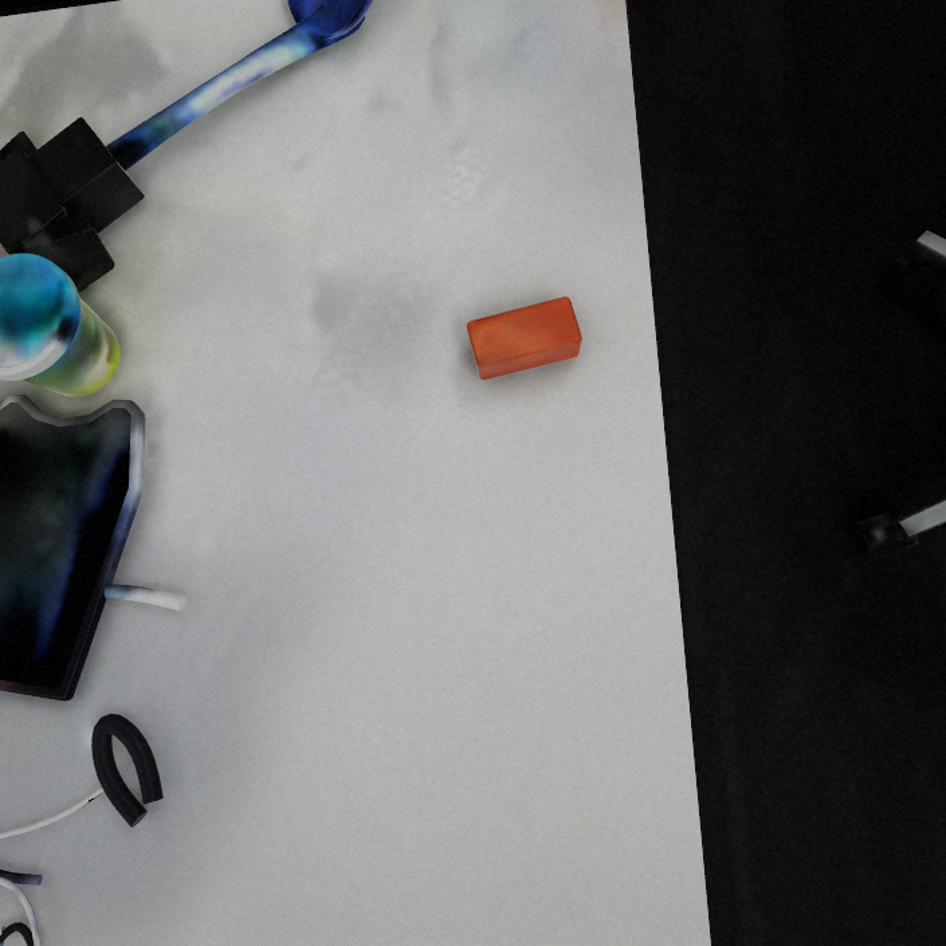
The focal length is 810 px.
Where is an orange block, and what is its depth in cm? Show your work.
Pixel: (534, 333)
Endpoints: (472, 351), (578, 324)
Size in pixels = √((578 − 472)² + (351 − 324)²) = 109 px
Real size ≈ 5.9 cm
Depth = focal length × real size ÷ size in pixels = 810 × 5.9 ÷ 109 = 43.8 cm
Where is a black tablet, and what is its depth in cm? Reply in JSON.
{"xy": [6, 493], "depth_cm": 49.5}
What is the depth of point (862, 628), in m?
1.080
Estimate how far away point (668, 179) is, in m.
1.285
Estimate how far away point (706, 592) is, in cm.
112.3
